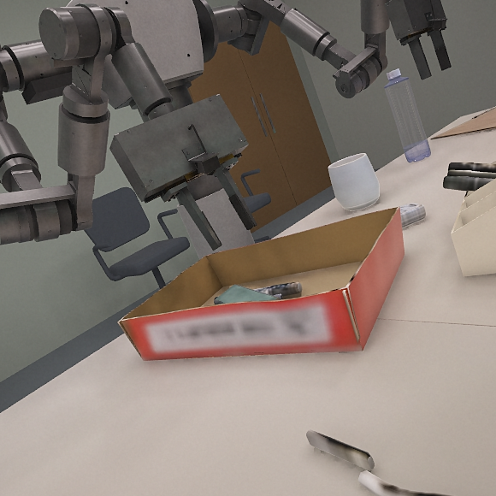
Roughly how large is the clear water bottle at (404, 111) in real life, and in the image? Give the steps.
Physical span ≈ 22.1 cm
Edges: (394, 77), (420, 160)
Apparent span = √((420 − 394)² + (160 − 77)²) = 87 px
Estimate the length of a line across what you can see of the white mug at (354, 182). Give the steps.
Physical span ≈ 9.0 cm
Edges: (333, 190), (376, 175)
Apparent span = √((376 − 333)² + (190 − 175)²) = 46 px
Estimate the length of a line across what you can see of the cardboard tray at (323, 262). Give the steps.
Physical span ≈ 35.5 cm
Edges: (130, 342), (395, 274)
Apparent span = √((395 − 130)² + (342 − 274)²) = 274 px
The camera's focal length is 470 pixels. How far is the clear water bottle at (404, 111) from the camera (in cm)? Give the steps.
Distance from the camera = focal length × physical span ÷ apparent span = 470 × 22.1 ÷ 87 = 119.4 cm
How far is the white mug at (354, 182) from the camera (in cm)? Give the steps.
Distance from the camera = focal length × physical span ÷ apparent span = 470 × 9.0 ÷ 46 = 92.0 cm
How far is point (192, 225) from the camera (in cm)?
120.9
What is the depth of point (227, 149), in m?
0.636
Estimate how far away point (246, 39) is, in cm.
140.5
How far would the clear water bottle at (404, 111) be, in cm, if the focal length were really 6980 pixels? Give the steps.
Distance from the camera = focal length × physical span ÷ apparent span = 6980 × 22.1 ÷ 87 = 1773.1 cm
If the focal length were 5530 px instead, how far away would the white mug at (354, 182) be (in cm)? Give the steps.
Distance from the camera = focal length × physical span ÷ apparent span = 5530 × 9.0 ÷ 46 = 1082.0 cm
